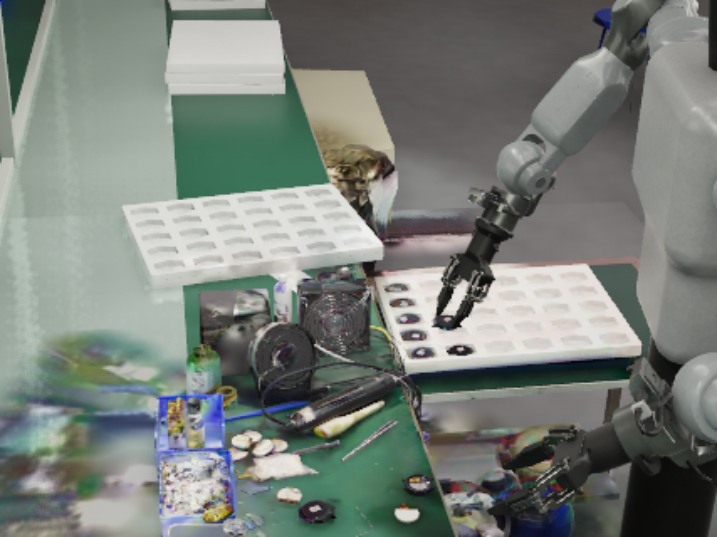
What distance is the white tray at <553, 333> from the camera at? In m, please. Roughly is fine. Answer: about 2.3 m
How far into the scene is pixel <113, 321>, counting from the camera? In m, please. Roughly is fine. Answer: about 2.2 m
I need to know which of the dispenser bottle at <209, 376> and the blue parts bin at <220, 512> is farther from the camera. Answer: the dispenser bottle
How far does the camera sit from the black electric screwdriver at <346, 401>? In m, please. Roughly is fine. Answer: about 1.9 m
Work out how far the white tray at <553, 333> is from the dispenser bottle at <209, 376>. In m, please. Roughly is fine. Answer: about 0.7 m
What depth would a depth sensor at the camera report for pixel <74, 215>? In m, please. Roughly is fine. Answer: about 2.6 m
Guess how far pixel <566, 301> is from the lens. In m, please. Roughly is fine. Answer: about 2.5 m
